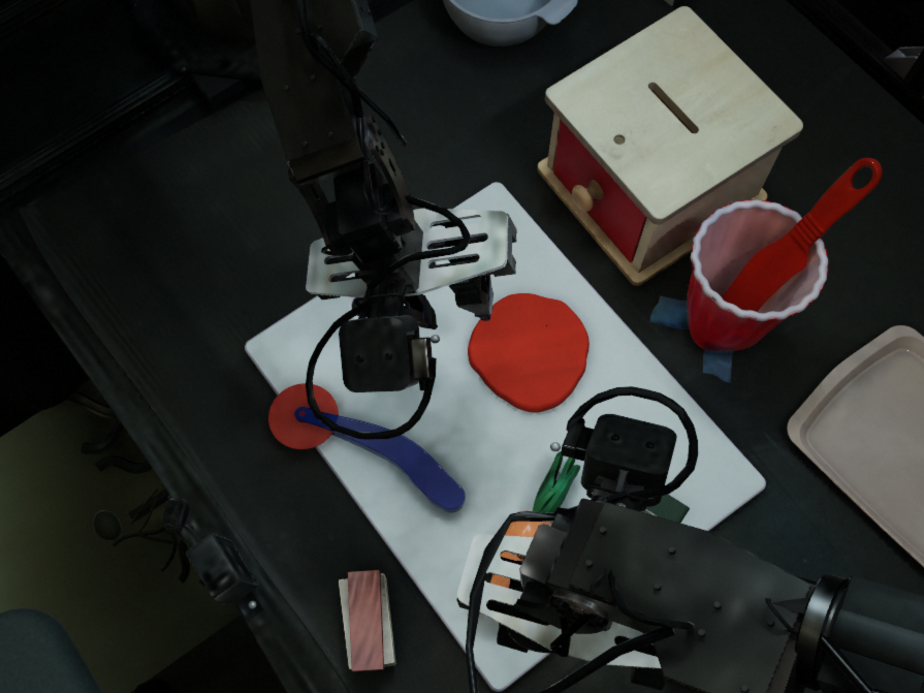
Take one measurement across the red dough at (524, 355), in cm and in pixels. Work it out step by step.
Actual size ~ 9.9 cm
Opposite edges: (490, 390), (571, 309)
Size in pixels = sqrt((571 - 490)**2 + (390 - 309)**2) = 115 px
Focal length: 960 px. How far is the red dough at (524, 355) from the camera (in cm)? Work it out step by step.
Distance from the camera = focal length * actual size / size in pixels = 960 * 9.9 / 115 = 82.6 cm
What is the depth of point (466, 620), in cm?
75.3
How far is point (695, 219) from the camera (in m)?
0.810
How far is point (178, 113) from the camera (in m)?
0.929
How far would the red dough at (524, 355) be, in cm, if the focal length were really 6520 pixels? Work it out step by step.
Distance from the camera = focal length * actual size / size in pixels = 6520 * 9.9 / 115 = 561.3 cm
